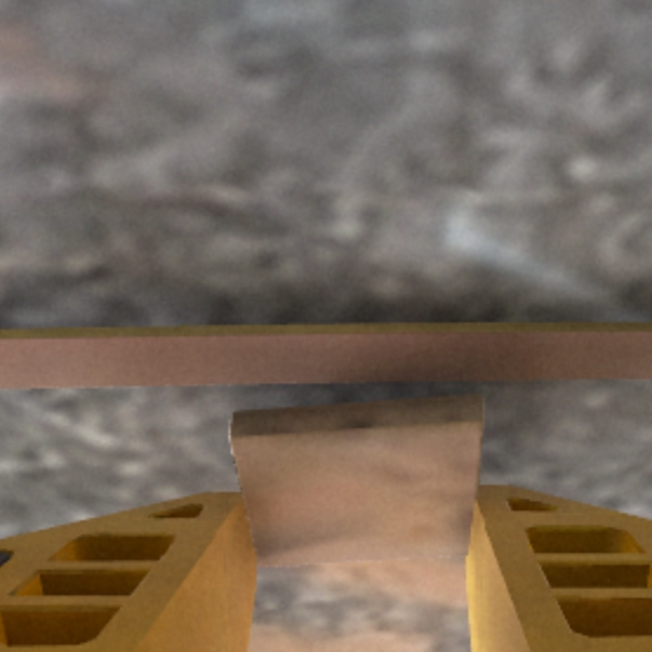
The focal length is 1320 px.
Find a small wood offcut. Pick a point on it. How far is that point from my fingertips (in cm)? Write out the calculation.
Where the fingertips would meet: at (363, 535), depth ~ 16.6 cm
Small wood offcut: at (323, 511), depth ~ 15.7 cm
Forward = object depth - fingertip depth = 15.7 - 16.6 = -0.9 cm
Right of the fingertips ~ -0.4 cm
Down from the fingertips ~ -0.4 cm
Distance = sqrt(forward**2 + right**2 + down**2) = sqrt((-0.9)**2 + (-0.4)**2 + (-0.4)**2) = 1.1 cm
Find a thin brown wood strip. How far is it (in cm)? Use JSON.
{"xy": [8, 354], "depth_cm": 13.8}
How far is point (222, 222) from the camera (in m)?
0.133
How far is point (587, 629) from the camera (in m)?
0.121
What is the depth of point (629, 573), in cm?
13.0
